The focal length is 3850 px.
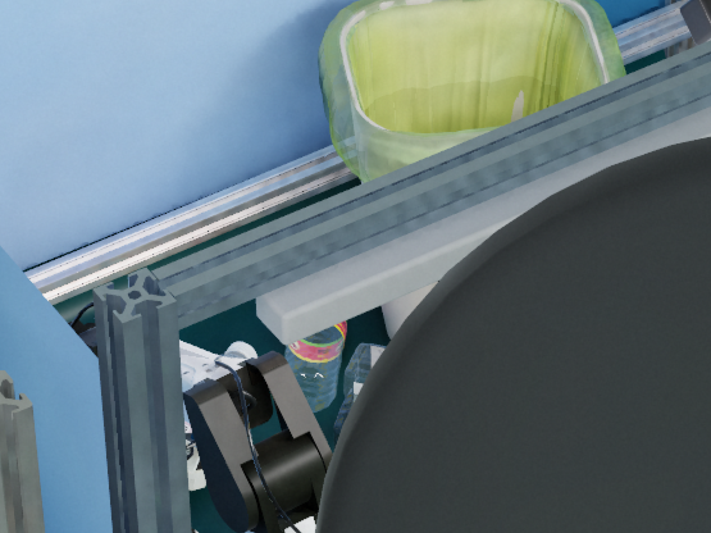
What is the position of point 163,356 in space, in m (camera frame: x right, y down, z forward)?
(-0.121, 0.057, 2.433)

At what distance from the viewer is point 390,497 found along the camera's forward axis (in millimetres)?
2169

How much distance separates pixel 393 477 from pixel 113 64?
65.31 inches

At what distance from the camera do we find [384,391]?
2.15 meters

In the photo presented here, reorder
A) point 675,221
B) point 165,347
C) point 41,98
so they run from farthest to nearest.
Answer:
1. point 41,98
2. point 165,347
3. point 675,221

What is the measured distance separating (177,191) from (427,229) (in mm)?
1418

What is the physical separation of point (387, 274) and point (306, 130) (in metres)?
1.50

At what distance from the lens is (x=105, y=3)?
12.210 feet

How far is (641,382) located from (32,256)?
1.78 m

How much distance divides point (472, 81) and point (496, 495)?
5.666 ft

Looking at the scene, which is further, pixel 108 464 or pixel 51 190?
pixel 51 190

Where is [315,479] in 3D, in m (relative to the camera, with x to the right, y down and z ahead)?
(-0.033, 0.177, 3.189)

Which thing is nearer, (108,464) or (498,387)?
(498,387)

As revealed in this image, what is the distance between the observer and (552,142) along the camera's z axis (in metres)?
2.53

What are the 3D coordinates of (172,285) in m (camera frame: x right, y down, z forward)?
(-0.115, 0.012, 2.424)

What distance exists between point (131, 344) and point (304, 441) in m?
0.79

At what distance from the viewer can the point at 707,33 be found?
2764mm

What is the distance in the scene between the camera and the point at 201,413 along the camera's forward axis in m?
3.16

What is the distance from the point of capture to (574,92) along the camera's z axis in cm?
379.3

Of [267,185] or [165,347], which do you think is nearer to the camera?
[165,347]

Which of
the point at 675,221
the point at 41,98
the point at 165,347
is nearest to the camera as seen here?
the point at 675,221

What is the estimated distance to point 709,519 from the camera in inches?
85.70

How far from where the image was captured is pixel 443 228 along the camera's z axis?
8.279 ft
